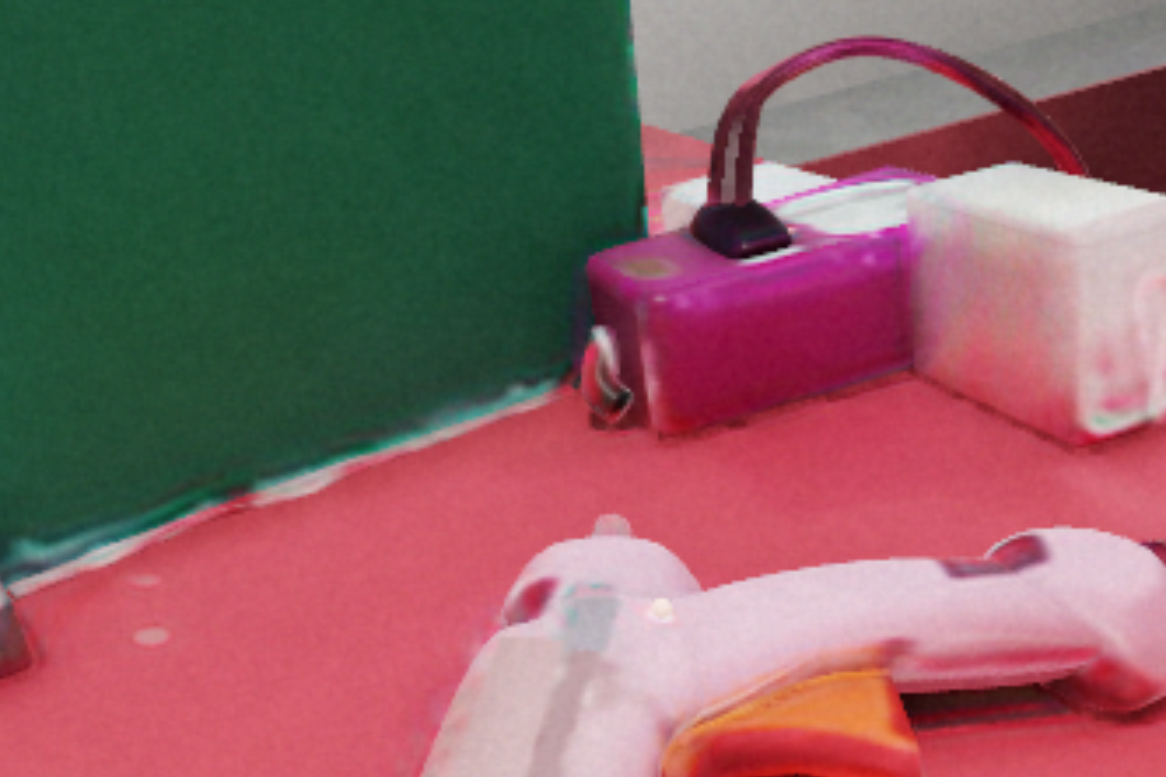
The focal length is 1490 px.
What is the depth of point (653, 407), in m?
0.347
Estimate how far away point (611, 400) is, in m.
0.356
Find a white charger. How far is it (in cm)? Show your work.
Pixel: (1111, 341)
Opposite edges: (1048, 433), (1061, 175)
Size in the image = √((1061 − 1048)² + (433 − 175)²) = 258 px
True size ≈ 5.6 cm
Depth = focal length × true size / size in the image = 1490 × 5.6 / 258 = 32.3 cm
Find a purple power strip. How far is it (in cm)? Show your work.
Pixel: (835, 302)
Opposite edges: (585, 351), (909, 256)
Size in the image = √((909 − 585)² + (351 − 256)²) = 338 px
True size ≈ 7.8 cm
Depth = focal length × true size / size in the image = 1490 × 7.8 / 338 = 34.4 cm
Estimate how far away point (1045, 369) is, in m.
0.308
